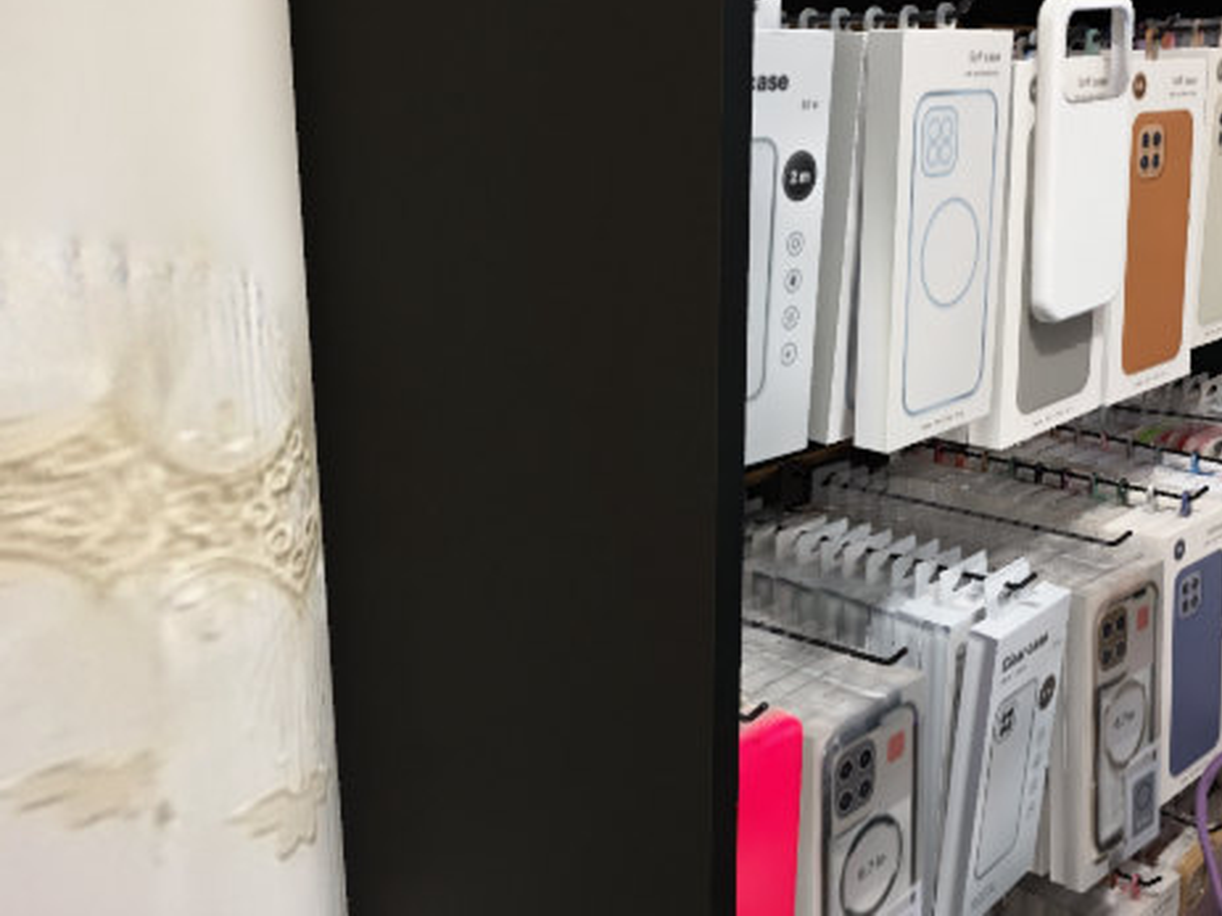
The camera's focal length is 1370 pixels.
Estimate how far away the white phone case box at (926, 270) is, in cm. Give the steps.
Real size ≈ 18.4 cm
Edges: (917, 440), (942, 3)
Size in the image = √((942 - 917)² + (440 - 3)²) = 438 px
Depth = focal length × real size / size in the image = 1370 × 18.4 / 438 = 57.6 cm
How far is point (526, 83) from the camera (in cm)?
50.3
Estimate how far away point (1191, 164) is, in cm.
77.7
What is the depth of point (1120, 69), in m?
0.672
